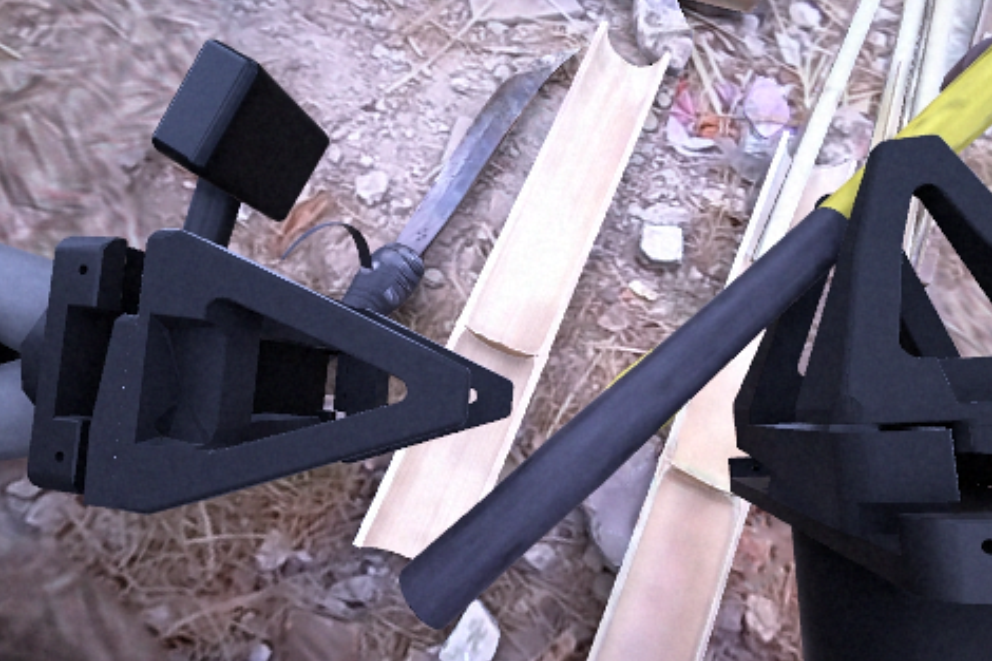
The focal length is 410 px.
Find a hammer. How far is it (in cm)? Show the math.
Location: (585, 455)
Edge pixels: (411, 608), (850, 213)
Size in the image = √((850 − 411)² + (608 − 213)²) = 591 px
Physical size ≈ 16.5 cm
Depth = focal length × physical size / size in the image = 410 × 16.5 / 591 = 11.4 cm
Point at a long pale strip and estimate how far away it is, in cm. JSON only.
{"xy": [942, 39], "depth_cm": 45.7}
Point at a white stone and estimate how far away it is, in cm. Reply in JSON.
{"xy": [461, 653], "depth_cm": 28.3}
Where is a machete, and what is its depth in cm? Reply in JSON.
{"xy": [402, 260], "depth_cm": 31.8}
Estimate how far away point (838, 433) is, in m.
0.088
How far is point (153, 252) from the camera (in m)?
0.094
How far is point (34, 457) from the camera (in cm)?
9.9
